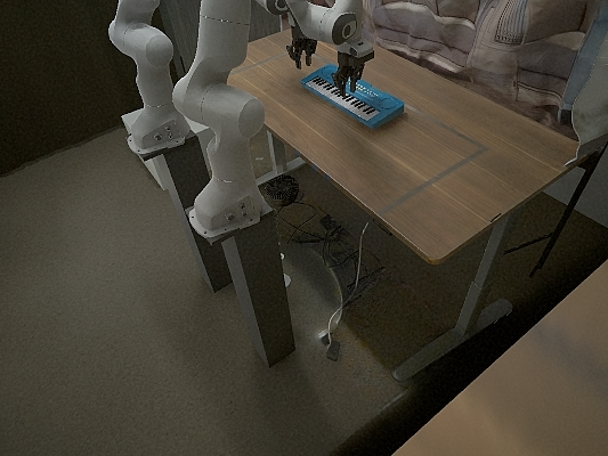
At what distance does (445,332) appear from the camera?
1943 millimetres

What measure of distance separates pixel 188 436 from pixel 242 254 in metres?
0.861

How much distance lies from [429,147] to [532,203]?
4.367ft

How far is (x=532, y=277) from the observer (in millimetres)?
2084

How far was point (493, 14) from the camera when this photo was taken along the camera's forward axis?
4.810ft

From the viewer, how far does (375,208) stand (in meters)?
1.279

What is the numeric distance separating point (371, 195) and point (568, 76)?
2.439ft

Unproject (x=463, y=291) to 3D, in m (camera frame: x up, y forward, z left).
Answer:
(-0.304, 2.084, -0.767)

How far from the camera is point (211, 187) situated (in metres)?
1.214

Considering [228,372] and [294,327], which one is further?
[294,327]

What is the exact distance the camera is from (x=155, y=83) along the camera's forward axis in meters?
1.403

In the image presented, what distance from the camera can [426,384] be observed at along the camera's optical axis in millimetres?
1786

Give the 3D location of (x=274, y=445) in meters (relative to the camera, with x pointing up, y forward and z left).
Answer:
(-0.827, 1.667, 0.112)

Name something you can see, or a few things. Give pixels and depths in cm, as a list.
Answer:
- floor fan (286, 192): 257.2 cm

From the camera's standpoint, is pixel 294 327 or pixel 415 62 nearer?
pixel 415 62

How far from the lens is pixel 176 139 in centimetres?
155.1

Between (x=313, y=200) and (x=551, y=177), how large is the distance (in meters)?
1.450
